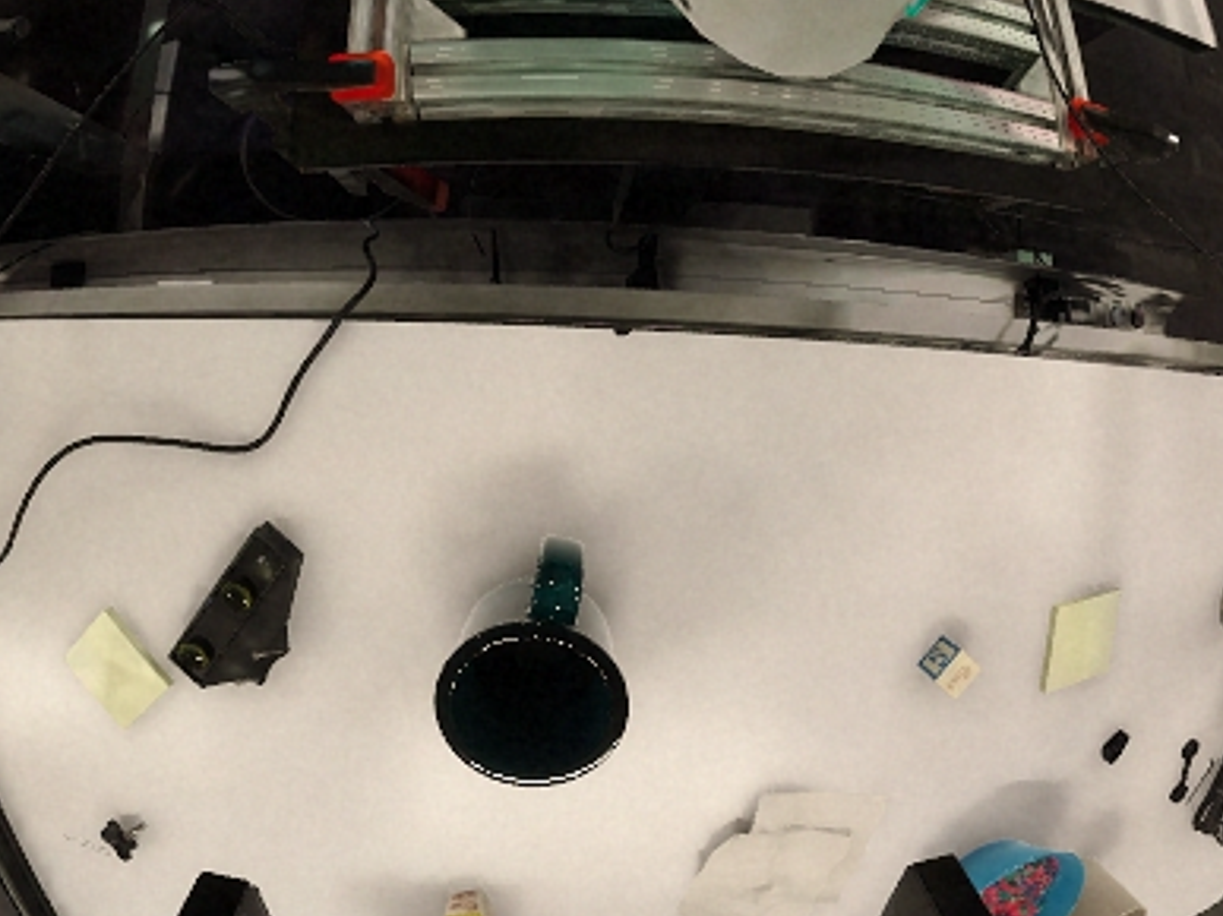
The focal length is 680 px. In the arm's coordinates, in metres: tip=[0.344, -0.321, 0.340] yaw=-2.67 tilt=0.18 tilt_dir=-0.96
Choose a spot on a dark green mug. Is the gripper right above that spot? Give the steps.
Dark green mug: at (513, 693)
Where the gripper would land: (565, 475)
Gap right in the image ≈ -0.032 m
Gap up in the image ≈ -0.142 m
Image right, in the arm's axes = (cos(yaw), sin(yaw)) = (cos(-2.67), sin(-2.67)) = (-0.891, -0.454)
Image up, in the arm's axes = (-sin(yaw), cos(yaw)) = (0.454, -0.891)
Move = gap right · image right + gap up · image up = -0.032 · (-0.891, -0.454) + (-0.142) · (0.454, -0.891) = (-0.036, 0.141) m
New position = tip + move = (0.344, -0.321) + (-0.036, 0.141) = (0.308, -0.180) m
Distance to move = √((-0.036)² + 0.141²) = 0.146 m
Lined up (within 0.02 m)? 0.146 ≥ 0.02, so no
